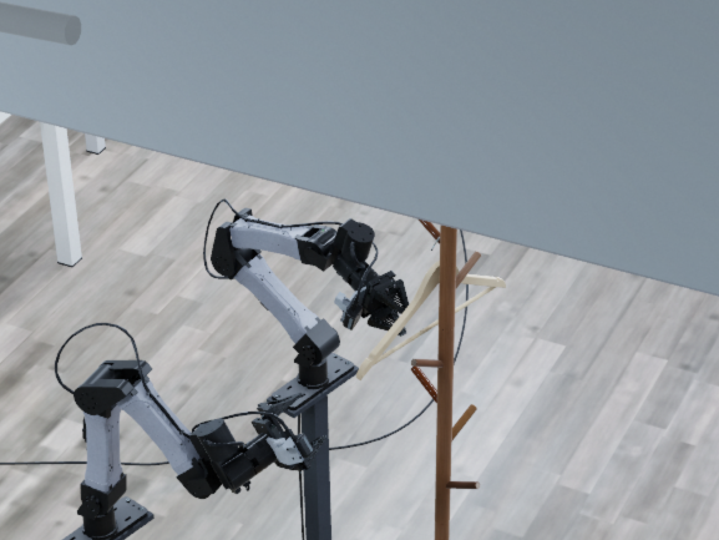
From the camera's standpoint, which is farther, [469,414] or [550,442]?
[550,442]

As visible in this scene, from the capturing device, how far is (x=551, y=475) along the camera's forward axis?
536.5cm

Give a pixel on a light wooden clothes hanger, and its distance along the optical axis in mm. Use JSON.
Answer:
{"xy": [418, 299], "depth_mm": 3790}

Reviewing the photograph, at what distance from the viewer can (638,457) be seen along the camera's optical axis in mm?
5424

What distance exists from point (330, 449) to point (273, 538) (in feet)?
1.271

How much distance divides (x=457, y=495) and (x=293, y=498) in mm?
452

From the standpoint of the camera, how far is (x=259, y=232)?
401.6 centimetres

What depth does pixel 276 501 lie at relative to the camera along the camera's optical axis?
208.47 inches

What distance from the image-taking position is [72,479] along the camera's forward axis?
5386 millimetres

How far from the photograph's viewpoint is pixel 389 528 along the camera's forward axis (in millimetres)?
5201

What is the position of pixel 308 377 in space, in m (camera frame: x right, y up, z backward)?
(-0.109, -0.230, -4.142)

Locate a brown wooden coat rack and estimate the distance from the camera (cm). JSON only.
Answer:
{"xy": [442, 472], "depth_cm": 406.6}

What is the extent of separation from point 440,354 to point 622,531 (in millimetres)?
1488

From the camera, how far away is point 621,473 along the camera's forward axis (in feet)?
17.612

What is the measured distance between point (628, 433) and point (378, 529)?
32.18 inches

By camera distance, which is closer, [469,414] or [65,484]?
[469,414]

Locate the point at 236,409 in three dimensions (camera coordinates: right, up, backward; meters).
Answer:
(-0.358, -0.406, -5.627)

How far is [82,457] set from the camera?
5.464 metres
